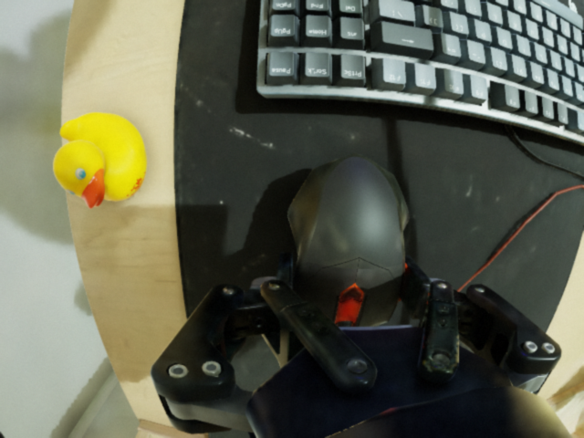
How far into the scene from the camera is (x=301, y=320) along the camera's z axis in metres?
0.089

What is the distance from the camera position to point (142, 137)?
0.190 metres

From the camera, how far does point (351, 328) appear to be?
0.317ft

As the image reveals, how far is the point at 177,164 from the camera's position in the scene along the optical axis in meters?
0.192

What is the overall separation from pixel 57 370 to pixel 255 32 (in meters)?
0.764

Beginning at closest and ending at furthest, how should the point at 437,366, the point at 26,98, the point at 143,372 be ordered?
the point at 437,366 < the point at 143,372 < the point at 26,98

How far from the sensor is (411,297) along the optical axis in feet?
0.450

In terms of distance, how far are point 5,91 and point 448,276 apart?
722mm

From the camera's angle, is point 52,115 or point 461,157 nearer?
point 461,157

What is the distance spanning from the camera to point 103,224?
8.30 inches

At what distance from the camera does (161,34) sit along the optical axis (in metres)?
0.167

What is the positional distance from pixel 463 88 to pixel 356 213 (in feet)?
0.335

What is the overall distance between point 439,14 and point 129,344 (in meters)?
0.386

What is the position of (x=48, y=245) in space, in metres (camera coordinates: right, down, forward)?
(-0.536, 0.059, 0.471)

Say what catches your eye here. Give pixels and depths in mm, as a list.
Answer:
- black cable (539, 159): 175 mm
- rubber duck (110, 159): 166 mm

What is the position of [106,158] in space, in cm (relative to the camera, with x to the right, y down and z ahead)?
(-12.6, -4.1, 16.3)

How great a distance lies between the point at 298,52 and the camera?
146 mm

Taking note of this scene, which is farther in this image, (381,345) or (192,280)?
(192,280)
